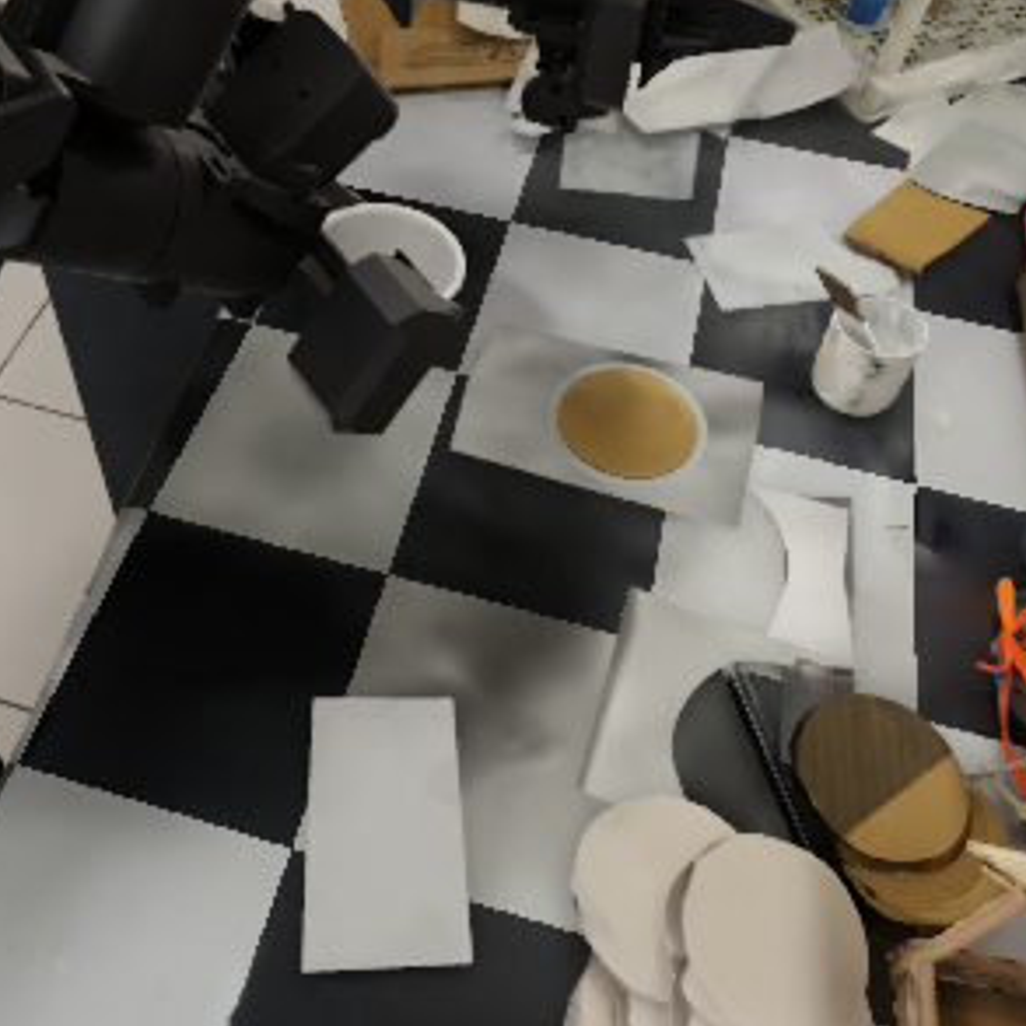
Question: From the image, estimate how long the small white sheet at pixel <365, 817> really is.
Answer: ~4.4 inches.

Question: Please work out how wide the small white sheet at pixel <365, 817> is.
Answer: ~2.6 inches.

Question: Report the depth value at the small white sheet at pixel <365, 817>.
Answer: ~18.7 inches.

